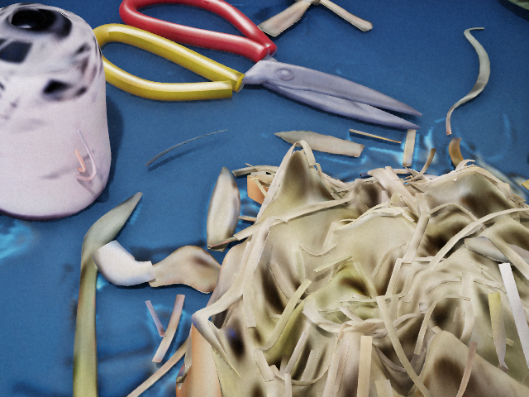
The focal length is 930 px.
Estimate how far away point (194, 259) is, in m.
0.465
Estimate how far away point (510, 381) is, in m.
0.342
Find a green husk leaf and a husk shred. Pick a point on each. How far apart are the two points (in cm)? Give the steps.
Green husk leaf: at (83, 356), depth ≈ 41.9 cm
Husk shred: at (222, 227), depth ≈ 48.7 cm
Difference in the image plane ≈ 8.2 cm
Depth difference = 48.7 - 41.9 = 6.8 cm
Total distance = √(difference in the image plane² + depth difference²) = √(8.2² + 6.8²) = 10.7 cm
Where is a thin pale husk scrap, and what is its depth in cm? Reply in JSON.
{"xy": [483, 69], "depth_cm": 61.4}
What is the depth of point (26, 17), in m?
0.447
